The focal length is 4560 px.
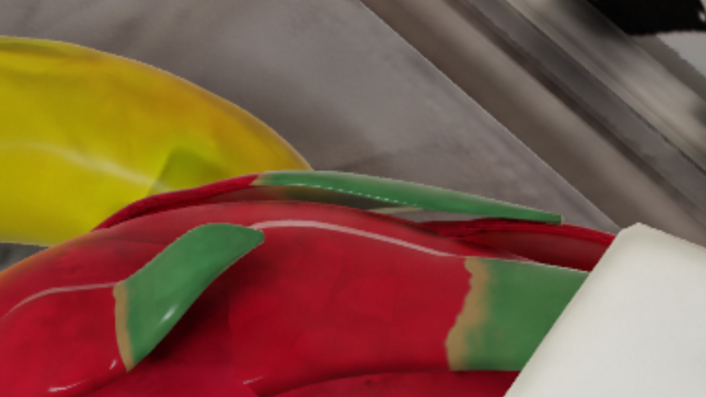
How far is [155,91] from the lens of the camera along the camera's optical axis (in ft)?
2.29

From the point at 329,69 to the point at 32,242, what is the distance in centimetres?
6.5

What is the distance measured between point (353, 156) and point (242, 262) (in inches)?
5.67

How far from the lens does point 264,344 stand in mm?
576

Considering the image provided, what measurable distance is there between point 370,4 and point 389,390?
0.660 feet

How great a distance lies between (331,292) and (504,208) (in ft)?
0.12

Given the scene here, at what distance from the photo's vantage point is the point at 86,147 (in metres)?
0.69

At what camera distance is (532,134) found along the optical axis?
750mm

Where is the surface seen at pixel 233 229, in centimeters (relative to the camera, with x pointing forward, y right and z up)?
(57.7, -1.5, -0.4)

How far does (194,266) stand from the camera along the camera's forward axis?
0.57 m

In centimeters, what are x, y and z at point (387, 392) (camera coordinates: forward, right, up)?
(57.7, 0.4, -2.5)

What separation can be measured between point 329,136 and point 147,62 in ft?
0.11

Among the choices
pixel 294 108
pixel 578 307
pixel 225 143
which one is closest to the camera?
pixel 578 307

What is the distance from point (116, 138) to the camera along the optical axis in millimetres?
692

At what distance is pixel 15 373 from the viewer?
0.58 meters

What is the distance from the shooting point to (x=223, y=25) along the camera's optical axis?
2.459 feet

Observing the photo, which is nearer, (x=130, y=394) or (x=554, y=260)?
(x=130, y=394)

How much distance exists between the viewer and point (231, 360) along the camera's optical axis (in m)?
0.58

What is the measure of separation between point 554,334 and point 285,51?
0.46 metres

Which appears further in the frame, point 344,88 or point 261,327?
point 344,88

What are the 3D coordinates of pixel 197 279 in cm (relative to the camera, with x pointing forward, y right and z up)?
(57.3, -2.0, -1.0)

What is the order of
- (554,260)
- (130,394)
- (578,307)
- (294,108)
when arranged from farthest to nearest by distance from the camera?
(294,108)
(554,260)
(130,394)
(578,307)

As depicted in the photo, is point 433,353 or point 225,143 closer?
point 433,353
